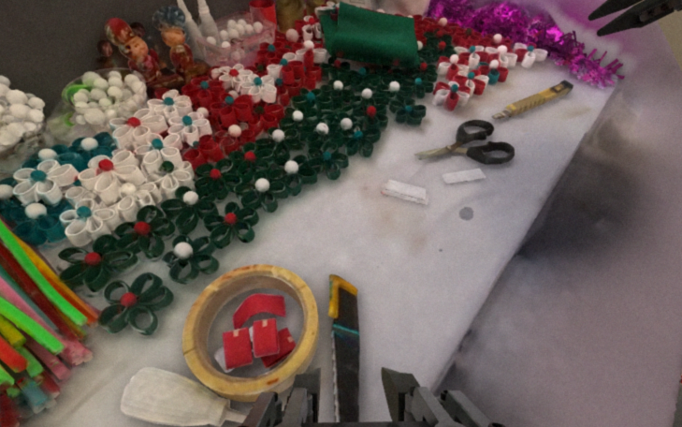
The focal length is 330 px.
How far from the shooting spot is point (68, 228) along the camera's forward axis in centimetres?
27.9

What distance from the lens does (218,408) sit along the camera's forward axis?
20.8 centimetres

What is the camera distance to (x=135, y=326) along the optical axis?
0.242 m

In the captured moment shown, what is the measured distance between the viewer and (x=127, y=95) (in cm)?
38.8

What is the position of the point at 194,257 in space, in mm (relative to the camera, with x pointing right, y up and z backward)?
(-119, -36, -274)

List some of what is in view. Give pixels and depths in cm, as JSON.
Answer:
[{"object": "black cutter", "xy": [344, 410], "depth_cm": 21.4}, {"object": "yellow tape roll", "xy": [197, 336], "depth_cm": 22.9}, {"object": "flower", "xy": [194, 255], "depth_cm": 27.3}, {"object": "white glue bottle", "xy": [191, 397], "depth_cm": 20.7}]

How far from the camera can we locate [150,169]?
12.69 inches

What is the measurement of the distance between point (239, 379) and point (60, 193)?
0.232 m

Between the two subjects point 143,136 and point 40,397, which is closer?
point 40,397

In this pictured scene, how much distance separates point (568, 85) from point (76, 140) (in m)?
0.605

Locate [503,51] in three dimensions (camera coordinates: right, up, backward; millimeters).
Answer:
(245, 242, -496)

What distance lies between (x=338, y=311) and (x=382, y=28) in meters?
0.418

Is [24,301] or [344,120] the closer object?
[24,301]

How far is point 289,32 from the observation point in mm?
490

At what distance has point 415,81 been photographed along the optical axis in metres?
0.451

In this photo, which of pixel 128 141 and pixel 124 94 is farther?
pixel 124 94

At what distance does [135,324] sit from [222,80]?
0.951 ft

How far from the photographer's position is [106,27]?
37.5 centimetres
